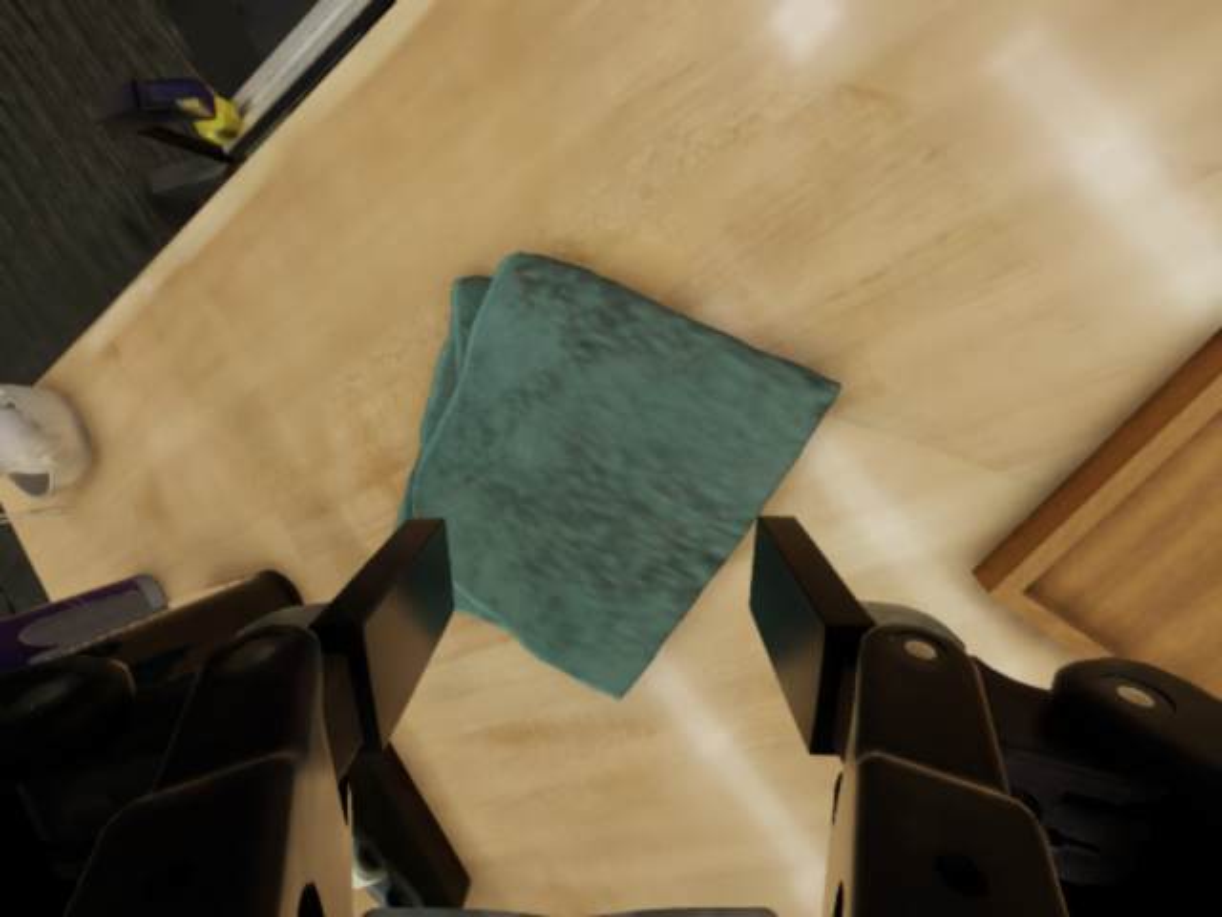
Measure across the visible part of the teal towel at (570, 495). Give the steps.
Physical size ≈ 20.0 cm
Edges: (506, 630), (662, 303)
Apparent size = √((662 − 506)² + (630 − 303)²) = 362 px
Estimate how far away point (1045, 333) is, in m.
0.220
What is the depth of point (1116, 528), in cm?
21.7
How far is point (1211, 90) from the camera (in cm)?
19.1
